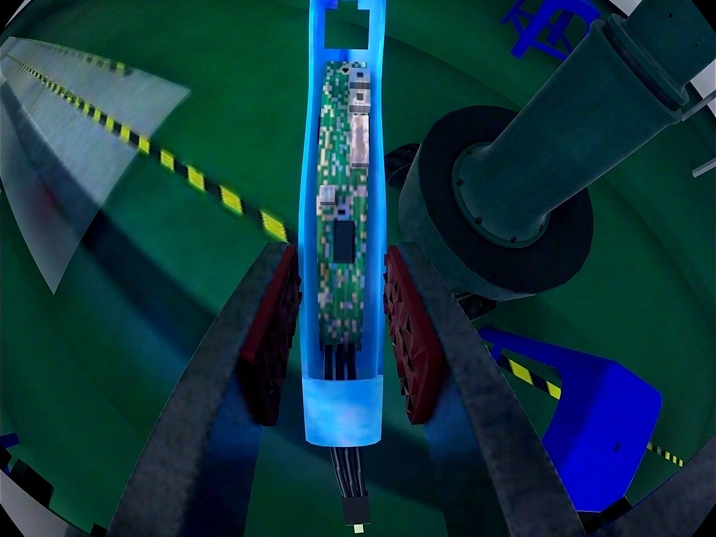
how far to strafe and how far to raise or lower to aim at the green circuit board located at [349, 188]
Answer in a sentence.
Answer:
The end effector points straight at the green circuit board located at [349, 188] after shifting 2mm to the right and 19mm up.
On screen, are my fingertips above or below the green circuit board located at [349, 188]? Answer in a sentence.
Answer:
The fingertips appear below the green circuit board located at [349, 188] in the image.
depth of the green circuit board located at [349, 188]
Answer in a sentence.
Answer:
In this image, the depth of the green circuit board located at [349, 188] is roughly 82mm.
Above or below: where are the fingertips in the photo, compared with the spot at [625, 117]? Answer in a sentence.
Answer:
The fingertips appear below the spot at [625, 117] in the photo.
